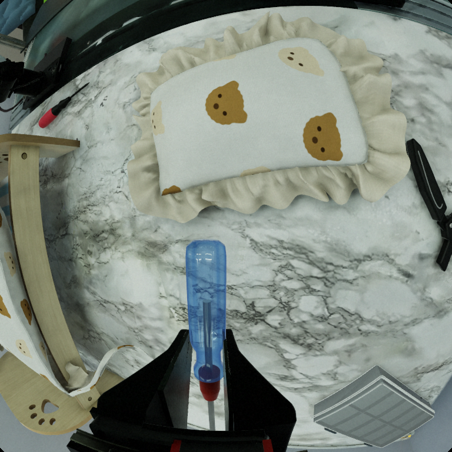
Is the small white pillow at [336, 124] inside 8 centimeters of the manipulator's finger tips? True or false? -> False.
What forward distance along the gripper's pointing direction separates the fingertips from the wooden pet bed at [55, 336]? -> 4.5 inches.
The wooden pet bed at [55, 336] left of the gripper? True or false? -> True.
